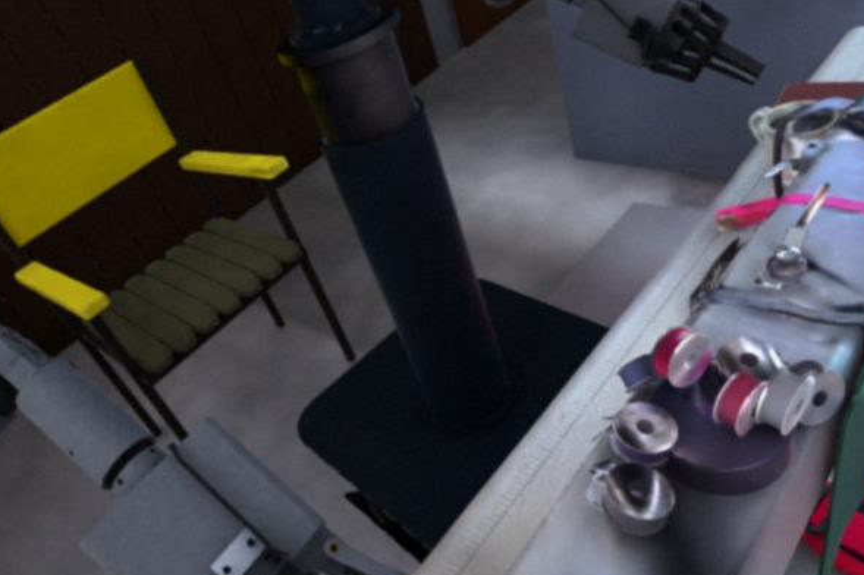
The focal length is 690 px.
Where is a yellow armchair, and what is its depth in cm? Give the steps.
Location: (134, 326)
Endpoints: (57, 314), (276, 190)
Size in the image = sqrt((276 - 57)**2 + (314 - 190)**2) = 252 px
Actual size ~ 58.9 cm
Depth = focal length * actual size / size in the image = 690 * 58.9 / 252 = 161.3 cm
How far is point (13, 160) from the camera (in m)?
1.464
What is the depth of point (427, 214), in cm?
97.4
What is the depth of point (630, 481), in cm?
21.6
